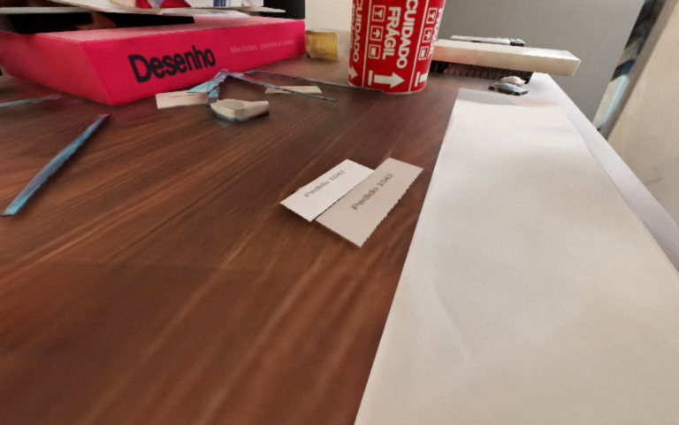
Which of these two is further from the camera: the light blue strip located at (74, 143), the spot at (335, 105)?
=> The spot at (335, 105).
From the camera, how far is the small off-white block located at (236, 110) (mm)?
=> ~193 millimeters.
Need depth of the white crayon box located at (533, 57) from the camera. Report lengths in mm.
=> ~299 millimeters.
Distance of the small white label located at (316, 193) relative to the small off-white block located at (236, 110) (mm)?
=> ~119 millimeters.
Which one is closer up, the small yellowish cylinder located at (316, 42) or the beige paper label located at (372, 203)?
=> The beige paper label.
